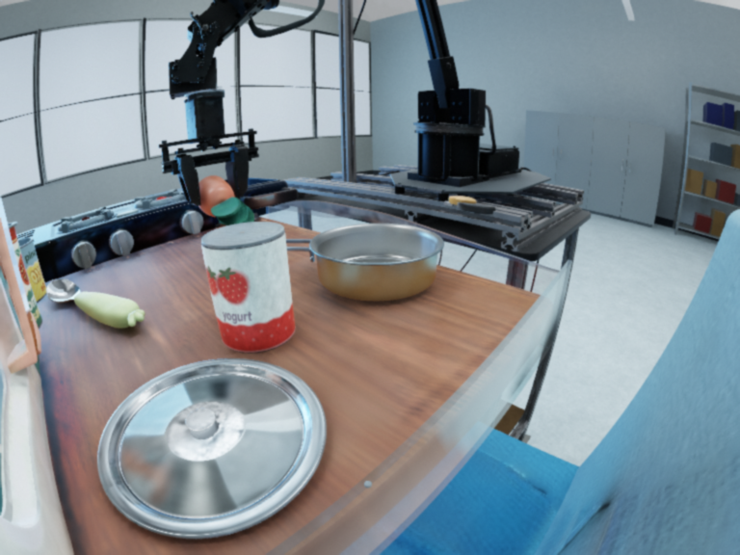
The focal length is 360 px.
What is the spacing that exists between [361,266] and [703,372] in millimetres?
231

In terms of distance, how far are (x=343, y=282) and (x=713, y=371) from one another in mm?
240

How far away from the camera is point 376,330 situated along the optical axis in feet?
0.659

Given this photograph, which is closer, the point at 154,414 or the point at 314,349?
the point at 154,414

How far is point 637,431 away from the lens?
0.216 metres

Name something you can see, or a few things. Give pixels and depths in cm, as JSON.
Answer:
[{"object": "green handled spoon", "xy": [127, 312], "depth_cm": 18.9}, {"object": "pot", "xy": [377, 277], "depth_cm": 22.1}, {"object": "stove knob", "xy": [83, 258], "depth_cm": 29.1}, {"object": "silver lid", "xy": [208, 417], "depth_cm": 12.1}]

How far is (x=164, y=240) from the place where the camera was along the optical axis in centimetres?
37.8

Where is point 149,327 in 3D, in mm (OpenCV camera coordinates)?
(-145, 33, 201)

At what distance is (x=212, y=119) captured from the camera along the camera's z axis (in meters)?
0.287

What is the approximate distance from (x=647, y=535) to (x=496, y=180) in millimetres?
460

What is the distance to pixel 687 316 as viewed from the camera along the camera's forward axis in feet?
0.727

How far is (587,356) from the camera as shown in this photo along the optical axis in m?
1.240

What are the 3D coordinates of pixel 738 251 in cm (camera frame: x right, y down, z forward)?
(25.0, -1.7, 14.7)

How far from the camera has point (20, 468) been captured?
0.208ft

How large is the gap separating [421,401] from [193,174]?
0.909 ft

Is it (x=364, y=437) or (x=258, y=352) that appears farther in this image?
(x=258, y=352)

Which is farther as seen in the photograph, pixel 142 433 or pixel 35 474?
pixel 142 433

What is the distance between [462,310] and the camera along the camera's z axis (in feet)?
0.719
